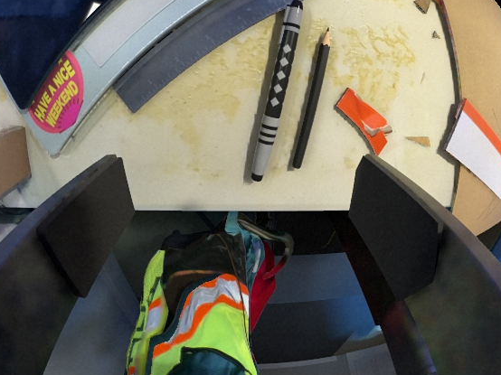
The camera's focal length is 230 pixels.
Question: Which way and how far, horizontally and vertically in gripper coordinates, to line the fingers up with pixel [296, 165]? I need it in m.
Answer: You'd move 0.043 m to the right and 0.030 m down.

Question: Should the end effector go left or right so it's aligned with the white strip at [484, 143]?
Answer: Right, I think.

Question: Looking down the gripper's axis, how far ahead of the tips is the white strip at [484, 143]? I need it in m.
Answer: Still 0.086 m.

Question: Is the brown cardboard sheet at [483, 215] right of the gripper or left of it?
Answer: For the brown cardboard sheet at [483, 215], it's right.

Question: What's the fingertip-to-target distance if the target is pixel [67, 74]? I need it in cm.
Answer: Approximately 16.9 cm.

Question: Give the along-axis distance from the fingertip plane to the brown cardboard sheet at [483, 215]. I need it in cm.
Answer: 8.9 cm in the pointing direction.

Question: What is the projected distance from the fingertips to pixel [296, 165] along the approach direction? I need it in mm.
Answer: Approx. 93 mm.

